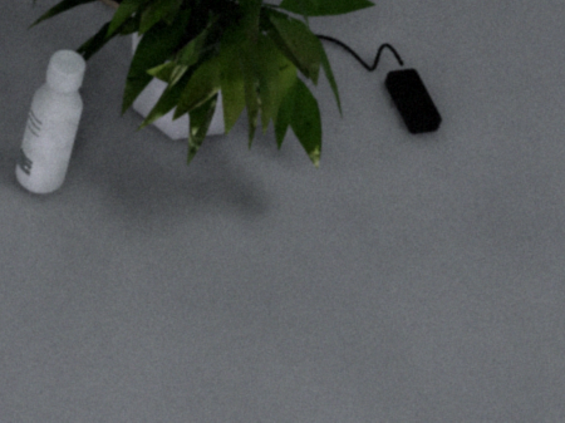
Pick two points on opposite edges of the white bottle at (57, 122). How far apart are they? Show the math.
Physical size ≈ 4.9 cm
Edges: (29, 114), (77, 128)
Apparent size = sqrt((77 - 29)^2 + (128 - 114)^2) = 50 px
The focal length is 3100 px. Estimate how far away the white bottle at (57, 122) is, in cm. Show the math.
Distance = focal length * physical size / apparent size = 3100 * 4.9 / 50 = 303.8 cm
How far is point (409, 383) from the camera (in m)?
2.984
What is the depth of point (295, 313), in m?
3.019
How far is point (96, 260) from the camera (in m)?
3.017
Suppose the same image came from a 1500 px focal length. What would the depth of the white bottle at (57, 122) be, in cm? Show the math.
Distance = focal length * physical size / apparent size = 1500 * 4.9 / 50 = 147.0 cm
